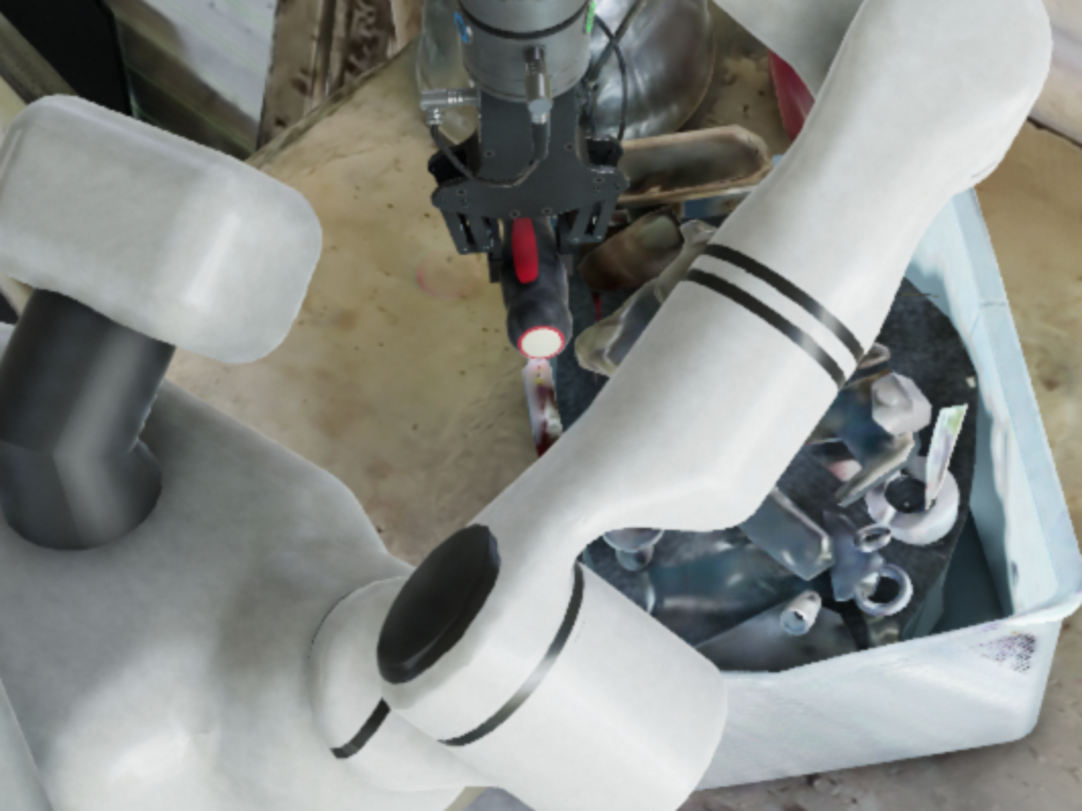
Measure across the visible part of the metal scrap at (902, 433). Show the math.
True span ≈ 6.4 cm
Endpoints: (866, 507), (922, 394)
Span in the image = √((922 − 866)² + (507 − 394)²) = 126 px
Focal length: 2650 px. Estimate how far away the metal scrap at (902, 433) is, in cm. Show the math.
Distance from the camera = focal length × true span / span in the image = 2650 × 6.4 / 126 = 134.6 cm
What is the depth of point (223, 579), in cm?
103.9
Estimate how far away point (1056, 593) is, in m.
1.283
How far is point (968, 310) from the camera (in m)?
1.435
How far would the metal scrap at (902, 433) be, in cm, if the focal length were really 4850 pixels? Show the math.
Distance from the camera = focal length × true span / span in the image = 4850 × 6.4 / 126 = 246.3 cm
